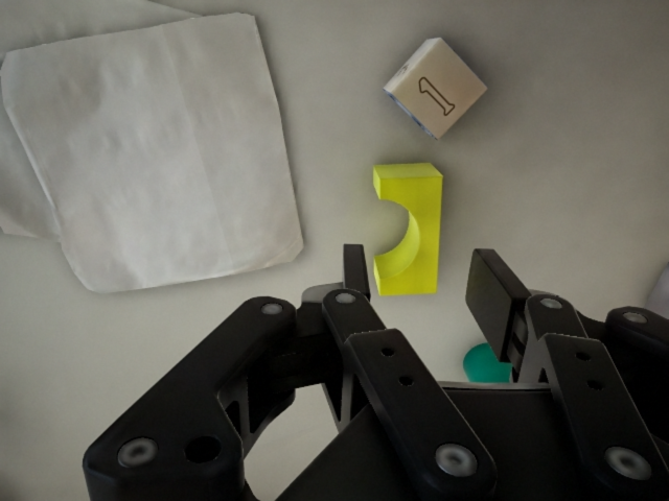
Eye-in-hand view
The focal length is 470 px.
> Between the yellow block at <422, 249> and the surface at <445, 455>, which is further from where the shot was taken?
The yellow block at <422, 249>
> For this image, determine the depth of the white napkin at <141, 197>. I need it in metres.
About 0.240 m
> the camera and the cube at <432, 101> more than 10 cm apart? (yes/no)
Yes
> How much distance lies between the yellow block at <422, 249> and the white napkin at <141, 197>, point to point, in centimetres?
About 14.3 cm
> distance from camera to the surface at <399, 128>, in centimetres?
About 23.6 cm
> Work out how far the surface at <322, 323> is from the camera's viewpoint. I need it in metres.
About 0.120 m
